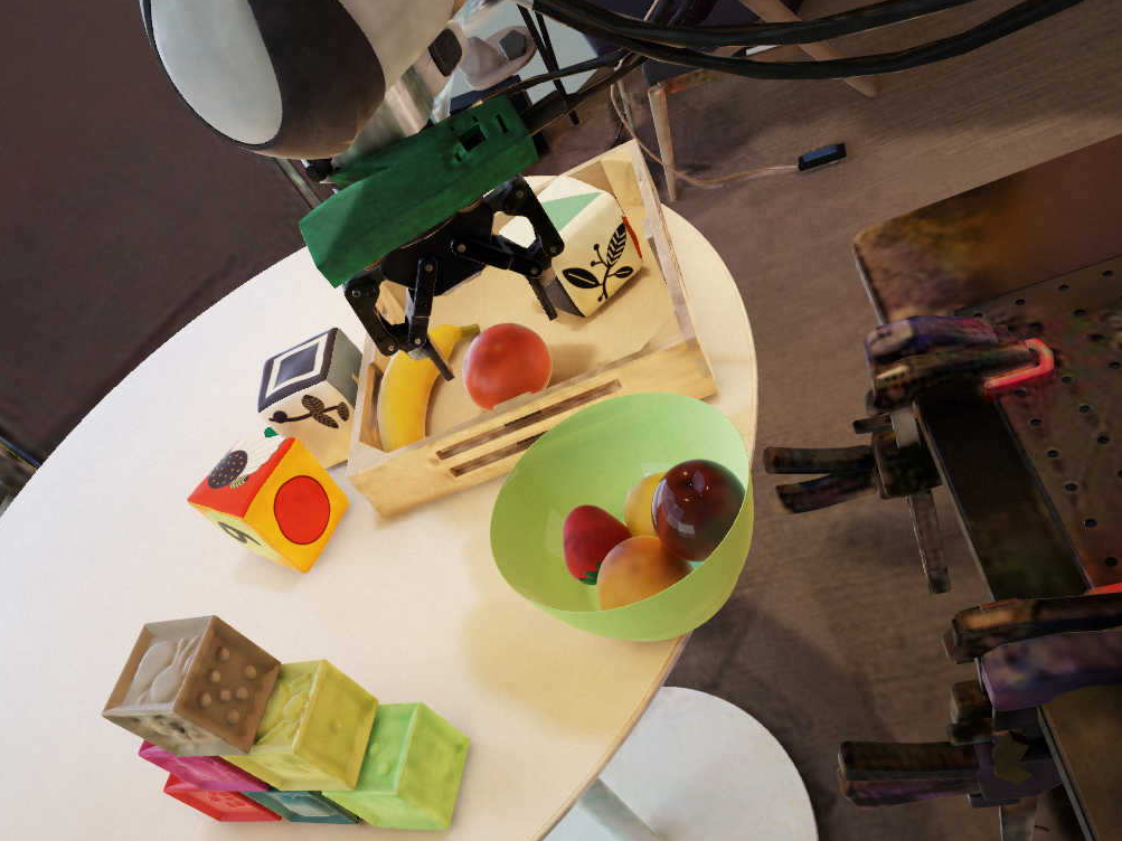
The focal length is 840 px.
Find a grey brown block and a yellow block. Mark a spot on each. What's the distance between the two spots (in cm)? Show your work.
Grey brown block: pixel (160, 702), depth ≈ 41.0 cm
Yellow block: pixel (303, 701), depth ≈ 44.3 cm
Offset across the image ≈ 6.2 cm
Depth offset = 44.3 - 41.0 = 3.3 cm
Total distance = √(offset across the image² + depth offset²) = √(6.2² + 3.3²) = 7.0 cm
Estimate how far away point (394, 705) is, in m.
0.480
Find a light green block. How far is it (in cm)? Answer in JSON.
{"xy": [396, 783], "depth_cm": 44.7}
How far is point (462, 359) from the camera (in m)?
0.757
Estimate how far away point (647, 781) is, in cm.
156.1
